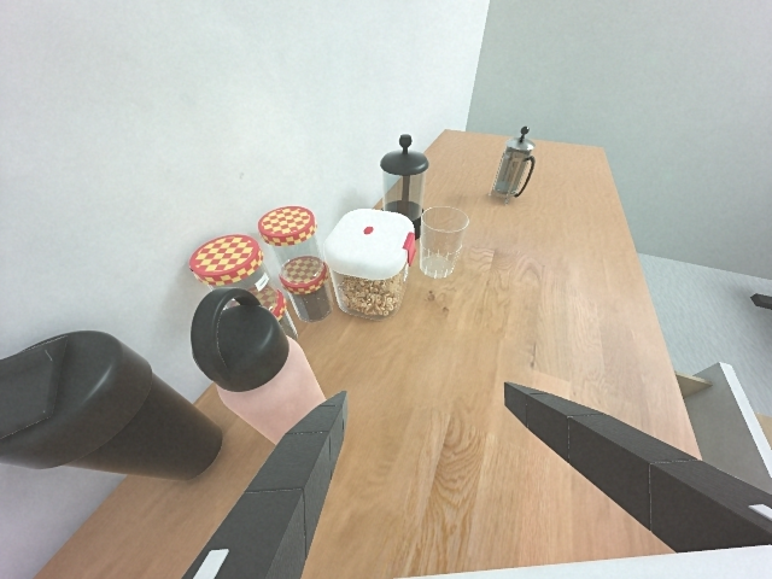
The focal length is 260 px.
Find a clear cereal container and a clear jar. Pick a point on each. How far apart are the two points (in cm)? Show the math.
Clear cereal container: pixel (360, 259), depth ≈ 38.7 cm
Clear jar: pixel (292, 268), depth ≈ 38.4 cm
Offset across the image ≈ 9.9 cm
Depth offset = 38.7 - 38.4 = 0.3 cm
Distance = sqrt(offset across the image^2 + depth offset^2) = sqrt(9.9^2 + 0.3^2) = 9.9 cm
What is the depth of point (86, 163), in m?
0.220
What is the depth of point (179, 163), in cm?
28.2
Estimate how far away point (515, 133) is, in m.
1.596
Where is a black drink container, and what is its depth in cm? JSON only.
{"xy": [171, 444], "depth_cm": 26.7}
